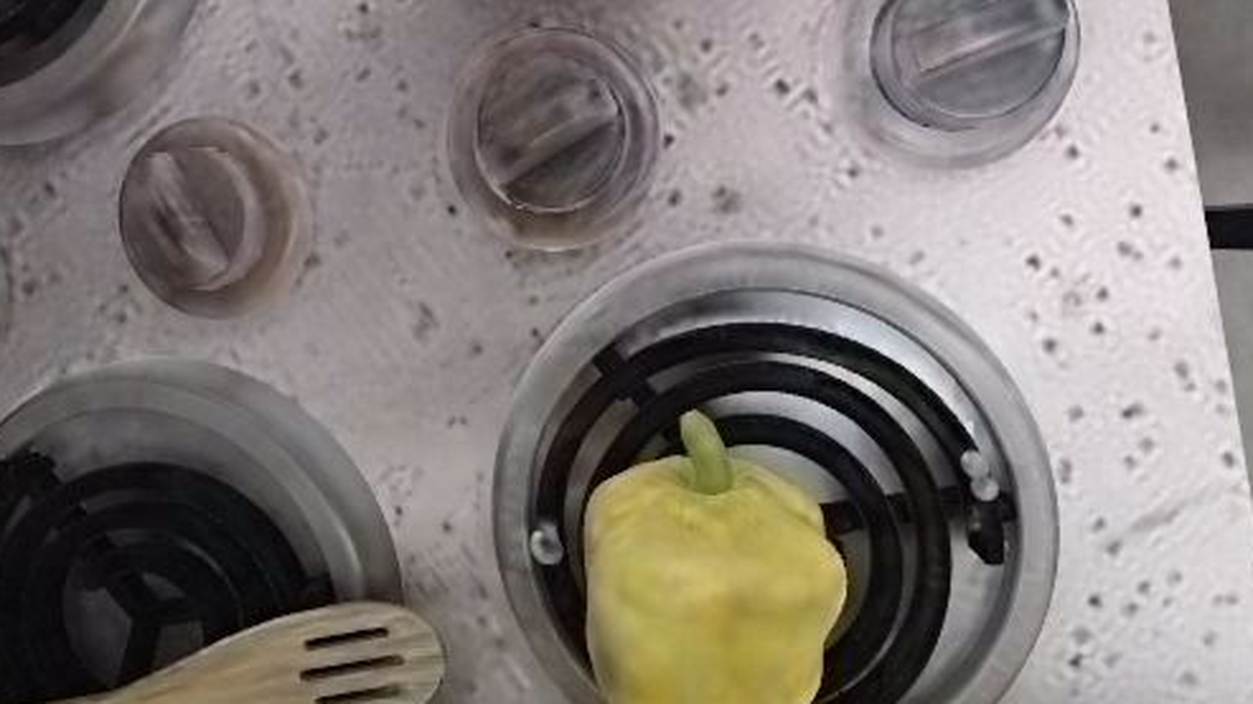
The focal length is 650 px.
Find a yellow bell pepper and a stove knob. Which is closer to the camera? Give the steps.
Yellow bell pepper: pixel (725, 578), depth ~ 9.9 cm
Stove knob: pixel (524, 120), depth ~ 14.1 cm
Comparison: 9.9 < 14.1
Answer: yellow bell pepper
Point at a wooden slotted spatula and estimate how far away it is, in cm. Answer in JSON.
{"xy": [199, 695], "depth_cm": 16.0}
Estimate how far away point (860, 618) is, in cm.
14.6
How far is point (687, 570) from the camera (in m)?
0.099
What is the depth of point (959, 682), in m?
0.149
